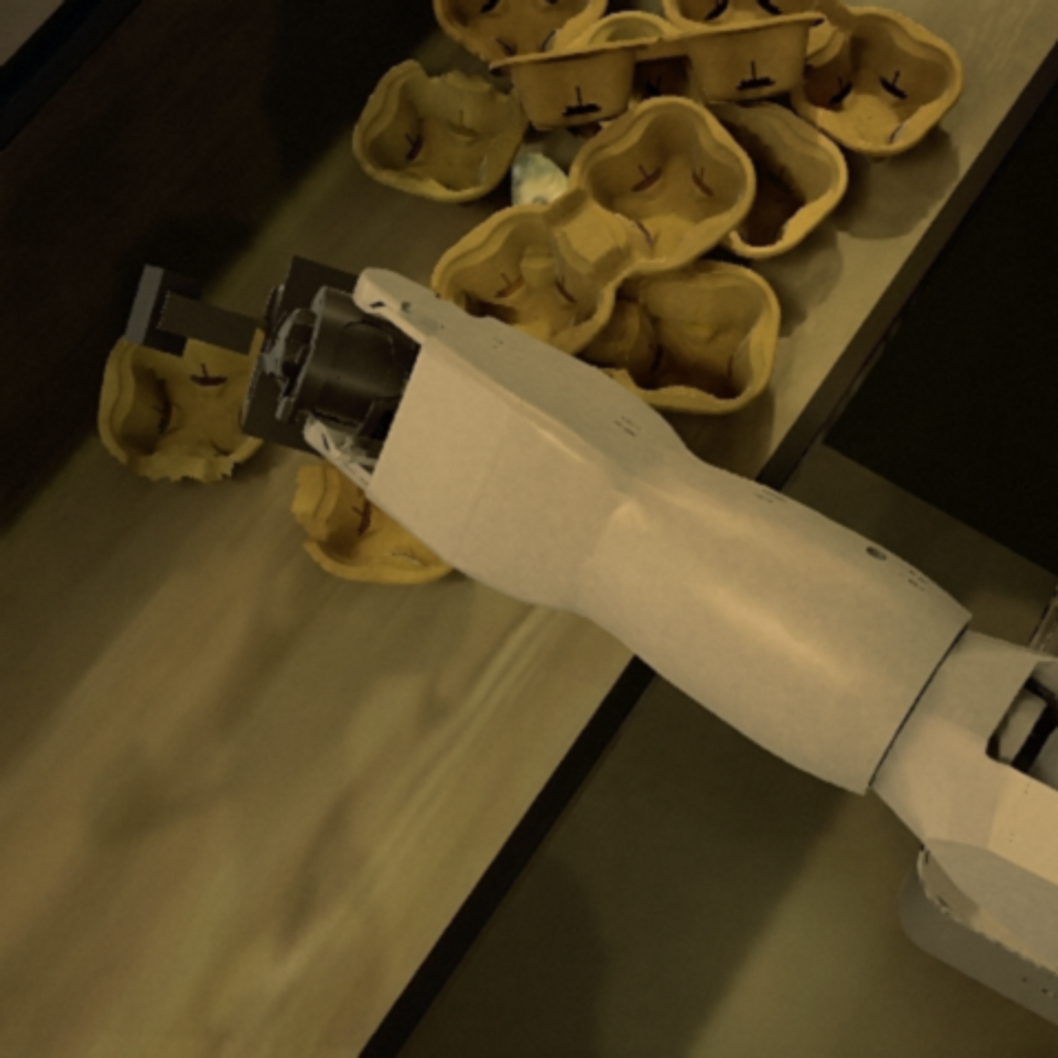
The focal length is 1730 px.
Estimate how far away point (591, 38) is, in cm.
118.1
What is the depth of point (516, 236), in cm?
110.5
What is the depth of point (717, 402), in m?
1.074
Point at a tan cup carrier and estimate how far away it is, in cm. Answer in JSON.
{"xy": [668, 148], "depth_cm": 112.6}
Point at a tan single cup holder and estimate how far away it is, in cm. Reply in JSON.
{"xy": [424, 150], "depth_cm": 119.4}
